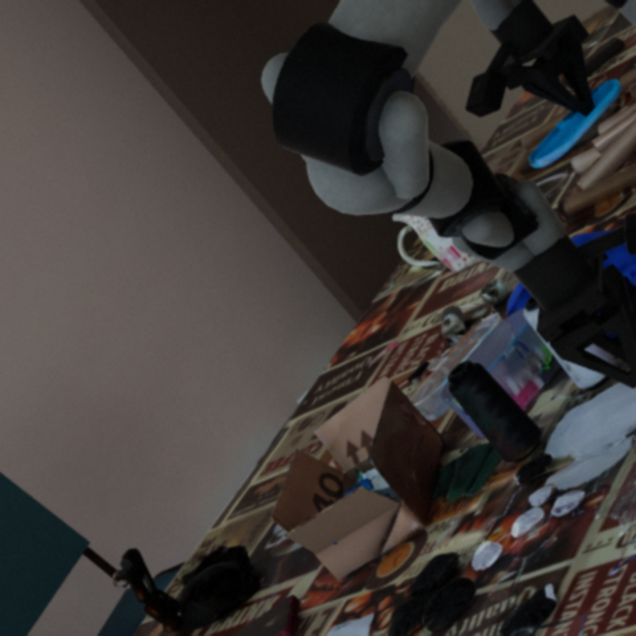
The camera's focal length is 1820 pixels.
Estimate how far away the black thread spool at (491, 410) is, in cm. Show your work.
Real size ≈ 11.3 cm
Edges: (453, 368), (530, 454)
Size in pixels = √((530 - 453)² + (454 - 368)²) = 115 px
Distance from the camera = focal length · real size / size in pixels = 1820 · 11.3 / 115 = 178.8 cm
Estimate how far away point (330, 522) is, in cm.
180.2
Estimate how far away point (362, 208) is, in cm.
124.3
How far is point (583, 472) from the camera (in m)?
1.660
